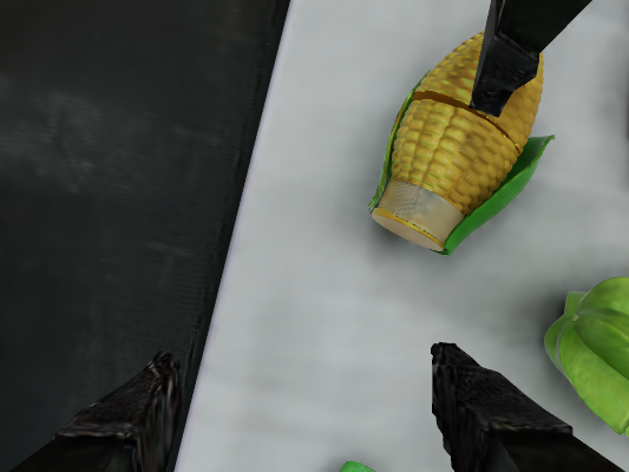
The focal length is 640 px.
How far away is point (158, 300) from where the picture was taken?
22.8 cm

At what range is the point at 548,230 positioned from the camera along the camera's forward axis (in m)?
0.239

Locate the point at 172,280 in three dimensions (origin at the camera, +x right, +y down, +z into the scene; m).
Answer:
(-0.051, 0.016, 0.229)

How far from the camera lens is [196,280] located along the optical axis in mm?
230

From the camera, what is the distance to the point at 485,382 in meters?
0.110

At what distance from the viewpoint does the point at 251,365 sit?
223 mm

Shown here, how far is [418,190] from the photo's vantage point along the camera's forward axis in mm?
196

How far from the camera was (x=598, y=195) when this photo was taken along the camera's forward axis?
242 millimetres

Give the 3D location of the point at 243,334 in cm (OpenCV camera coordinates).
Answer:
(-2.5, 3.5, 22.3)

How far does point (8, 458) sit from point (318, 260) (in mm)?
127

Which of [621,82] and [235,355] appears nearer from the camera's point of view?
[235,355]

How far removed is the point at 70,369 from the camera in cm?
22.3

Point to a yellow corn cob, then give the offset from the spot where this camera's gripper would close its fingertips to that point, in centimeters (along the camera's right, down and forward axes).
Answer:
(424, 208), offset (3.5, -3.3, 6.9)

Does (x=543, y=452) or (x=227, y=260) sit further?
(x=227, y=260)

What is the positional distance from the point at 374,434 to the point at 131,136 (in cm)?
13.8

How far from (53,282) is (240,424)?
0.270 feet

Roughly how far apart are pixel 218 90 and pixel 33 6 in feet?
0.233

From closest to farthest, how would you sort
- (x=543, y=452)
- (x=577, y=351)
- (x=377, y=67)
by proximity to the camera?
1. (x=543, y=452)
2. (x=577, y=351)
3. (x=377, y=67)
